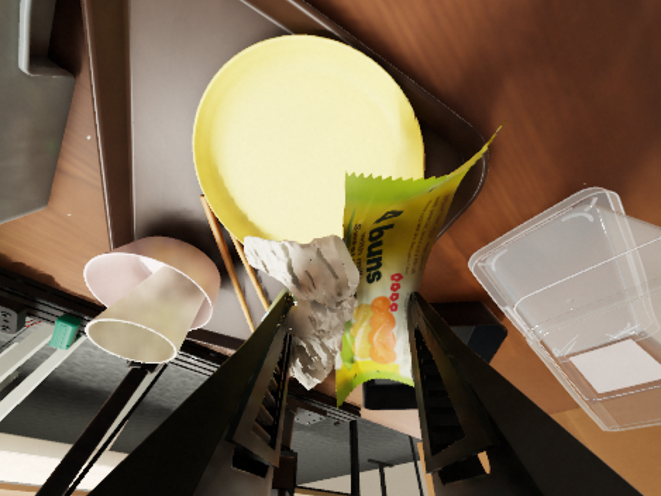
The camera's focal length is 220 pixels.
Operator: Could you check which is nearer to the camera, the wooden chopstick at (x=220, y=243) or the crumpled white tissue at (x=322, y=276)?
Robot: The crumpled white tissue.
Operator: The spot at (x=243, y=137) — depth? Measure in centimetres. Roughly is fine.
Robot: Around 18 centimetres.
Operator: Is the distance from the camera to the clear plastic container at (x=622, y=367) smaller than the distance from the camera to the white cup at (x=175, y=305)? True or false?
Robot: False.
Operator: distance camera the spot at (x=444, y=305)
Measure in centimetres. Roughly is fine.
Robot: Around 29 centimetres.
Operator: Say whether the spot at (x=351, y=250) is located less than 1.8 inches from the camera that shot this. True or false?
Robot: False.
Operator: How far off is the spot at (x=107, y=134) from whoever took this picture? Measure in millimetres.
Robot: Around 179 millimetres.
